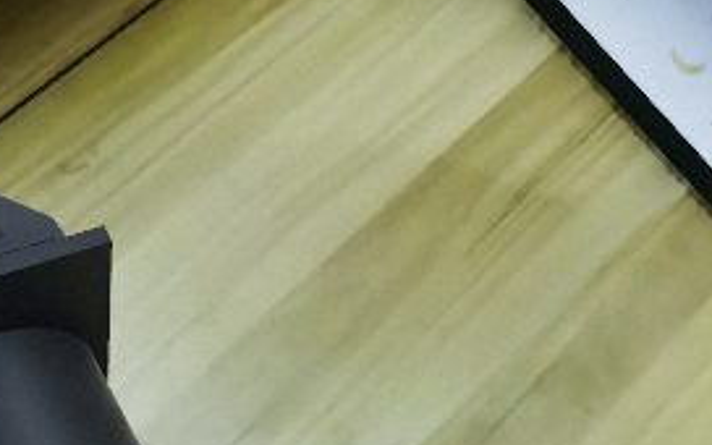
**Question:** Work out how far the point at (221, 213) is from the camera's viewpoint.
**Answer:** 79.3 cm

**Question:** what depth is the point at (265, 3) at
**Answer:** 85.2 cm

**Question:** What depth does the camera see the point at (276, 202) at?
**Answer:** 80.2 cm

